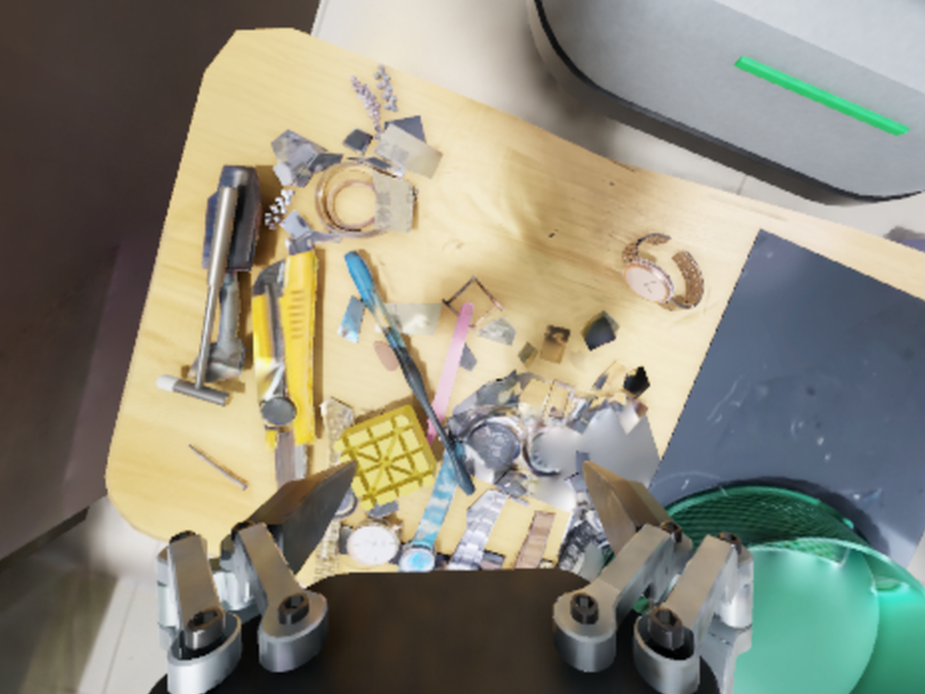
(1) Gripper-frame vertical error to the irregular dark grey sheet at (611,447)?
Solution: 4.7 cm down
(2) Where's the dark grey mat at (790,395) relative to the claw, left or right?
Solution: right
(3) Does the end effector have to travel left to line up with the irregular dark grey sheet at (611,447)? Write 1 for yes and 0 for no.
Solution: 0
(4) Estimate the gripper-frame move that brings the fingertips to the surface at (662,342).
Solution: 14.9 cm to the right, 4.0 cm up, 12.5 cm forward
